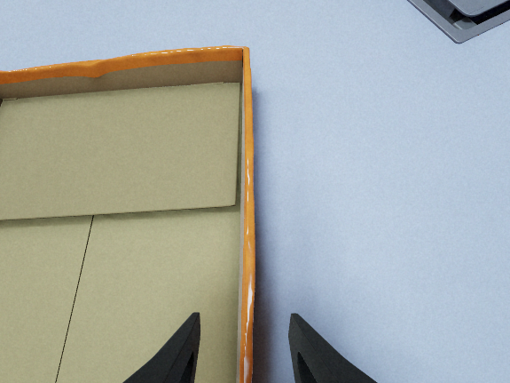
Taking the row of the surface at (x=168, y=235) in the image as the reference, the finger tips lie below it.
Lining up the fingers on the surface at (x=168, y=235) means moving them 56 mm to the left and 12 mm up.
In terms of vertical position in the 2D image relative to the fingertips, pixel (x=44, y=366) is further down.
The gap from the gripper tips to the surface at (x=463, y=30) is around 280 mm.
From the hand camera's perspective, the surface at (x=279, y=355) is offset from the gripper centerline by 46 mm down.
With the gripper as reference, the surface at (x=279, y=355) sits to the right.
